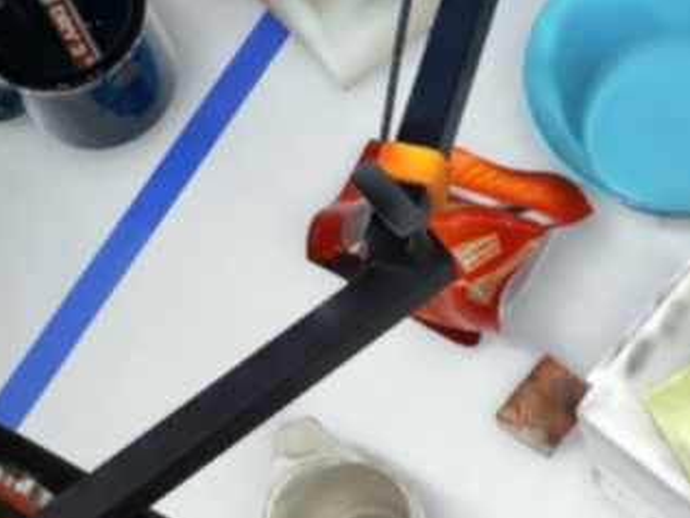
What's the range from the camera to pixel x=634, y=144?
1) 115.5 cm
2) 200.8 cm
1
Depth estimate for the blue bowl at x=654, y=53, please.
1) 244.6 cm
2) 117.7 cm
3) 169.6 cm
2
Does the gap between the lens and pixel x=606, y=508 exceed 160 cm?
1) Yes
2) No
2
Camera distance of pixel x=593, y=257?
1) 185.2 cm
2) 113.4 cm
2
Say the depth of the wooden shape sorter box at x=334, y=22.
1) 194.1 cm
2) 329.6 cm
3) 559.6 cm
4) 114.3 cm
4
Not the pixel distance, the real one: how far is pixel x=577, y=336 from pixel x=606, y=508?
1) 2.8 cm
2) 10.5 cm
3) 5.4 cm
2
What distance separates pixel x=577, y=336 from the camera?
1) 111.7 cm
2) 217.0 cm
1
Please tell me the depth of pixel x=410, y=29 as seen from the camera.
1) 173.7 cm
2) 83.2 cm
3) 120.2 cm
3
